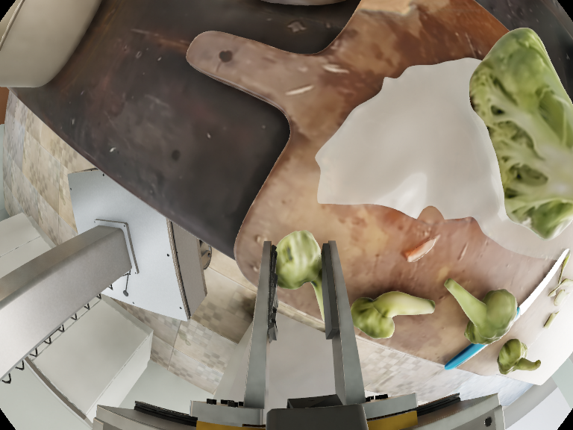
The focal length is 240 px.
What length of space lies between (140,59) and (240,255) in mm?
197

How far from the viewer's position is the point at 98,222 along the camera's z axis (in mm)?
644

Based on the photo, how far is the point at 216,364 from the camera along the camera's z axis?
1391 mm

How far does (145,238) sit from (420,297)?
0.722 metres

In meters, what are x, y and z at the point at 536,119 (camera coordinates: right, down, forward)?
(0.138, -0.053, 0.071)

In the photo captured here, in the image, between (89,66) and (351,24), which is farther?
(89,66)

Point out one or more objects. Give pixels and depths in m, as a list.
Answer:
- translucent bag [401,166]: 0.124 m
- paring knife [539,289]: 0.132 m
- green broccoli floret [362,316]: 0.140 m

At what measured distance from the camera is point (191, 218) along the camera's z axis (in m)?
0.192

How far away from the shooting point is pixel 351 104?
0.414 ft

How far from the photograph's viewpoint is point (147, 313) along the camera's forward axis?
4.409 feet

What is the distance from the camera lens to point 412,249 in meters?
0.147

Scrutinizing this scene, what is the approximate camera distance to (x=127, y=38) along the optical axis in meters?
0.148

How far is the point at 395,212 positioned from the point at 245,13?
18.4 centimetres

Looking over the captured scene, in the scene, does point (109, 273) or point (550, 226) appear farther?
point (109, 273)

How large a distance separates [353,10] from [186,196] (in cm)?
19.9

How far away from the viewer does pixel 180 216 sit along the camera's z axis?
0.634 ft

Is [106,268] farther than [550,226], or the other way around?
[106,268]

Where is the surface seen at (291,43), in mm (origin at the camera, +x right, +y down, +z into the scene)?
(3, -122, 140)
